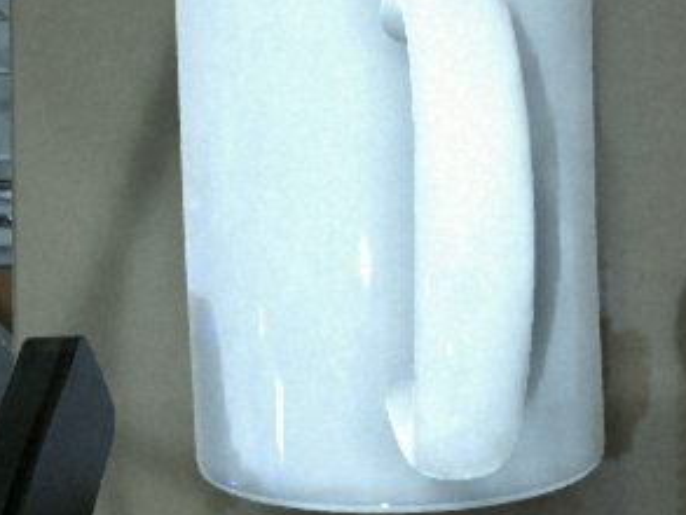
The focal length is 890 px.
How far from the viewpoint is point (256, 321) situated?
0.490ft

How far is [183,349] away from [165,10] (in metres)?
0.086

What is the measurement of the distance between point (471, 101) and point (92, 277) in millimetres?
155

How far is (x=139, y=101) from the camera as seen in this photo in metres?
0.229

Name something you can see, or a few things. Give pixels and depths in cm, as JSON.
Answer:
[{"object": "white mug", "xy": [373, 373], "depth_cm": 14.2}]

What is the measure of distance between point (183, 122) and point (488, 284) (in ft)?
0.279

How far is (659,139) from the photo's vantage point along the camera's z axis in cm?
21.1

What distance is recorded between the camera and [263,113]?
0.146 metres

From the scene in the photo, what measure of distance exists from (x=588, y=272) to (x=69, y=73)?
144 mm

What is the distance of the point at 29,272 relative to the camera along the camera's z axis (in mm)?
235

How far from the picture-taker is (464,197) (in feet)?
0.327

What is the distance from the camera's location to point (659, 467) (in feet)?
0.704

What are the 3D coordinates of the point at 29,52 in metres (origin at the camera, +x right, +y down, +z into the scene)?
(-0.080, -0.053, 0.233)

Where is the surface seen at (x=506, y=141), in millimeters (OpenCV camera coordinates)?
(19, -13, 101)

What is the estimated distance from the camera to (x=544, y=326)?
0.487 ft
